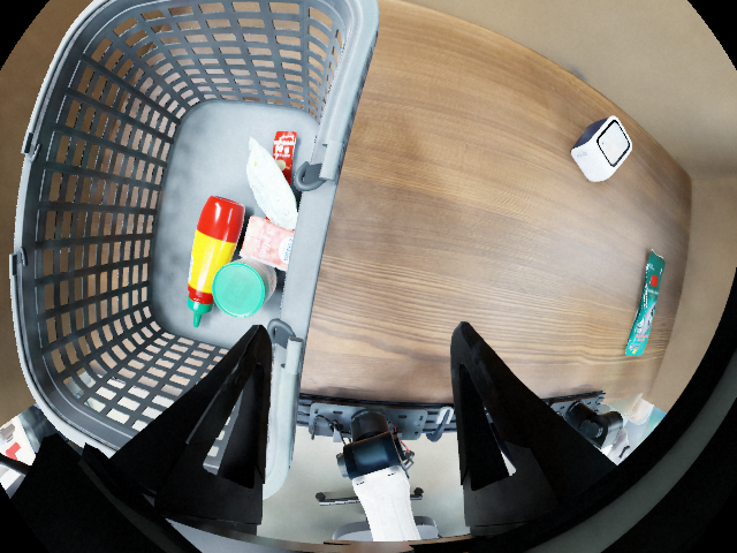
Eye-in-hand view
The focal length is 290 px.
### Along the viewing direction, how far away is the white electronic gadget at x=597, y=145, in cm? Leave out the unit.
39.4

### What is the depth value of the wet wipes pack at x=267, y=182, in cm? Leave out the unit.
31.8

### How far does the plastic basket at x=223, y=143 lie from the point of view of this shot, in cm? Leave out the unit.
35.7

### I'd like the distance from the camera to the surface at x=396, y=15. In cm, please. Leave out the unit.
37.3

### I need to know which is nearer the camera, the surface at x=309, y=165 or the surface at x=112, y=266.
surface at x=309, y=165

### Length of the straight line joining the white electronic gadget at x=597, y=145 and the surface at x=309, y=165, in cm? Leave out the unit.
56.2

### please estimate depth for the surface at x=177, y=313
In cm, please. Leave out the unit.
38.5

